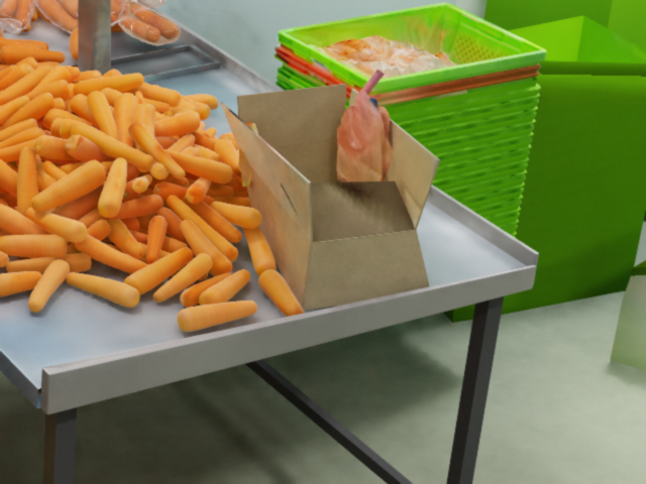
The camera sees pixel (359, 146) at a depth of three hundred fifty centimetres.
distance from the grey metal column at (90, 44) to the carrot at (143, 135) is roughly seventy-six centimetres
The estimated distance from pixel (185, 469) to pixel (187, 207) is one hundred centimetres.
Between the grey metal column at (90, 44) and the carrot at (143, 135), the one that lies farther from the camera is the grey metal column.
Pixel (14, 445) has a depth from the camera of four hundred twenty-eight centimetres.
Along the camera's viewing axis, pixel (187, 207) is three hundred forty-eight centimetres out.
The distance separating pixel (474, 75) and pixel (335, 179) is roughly seventy-six centimetres.
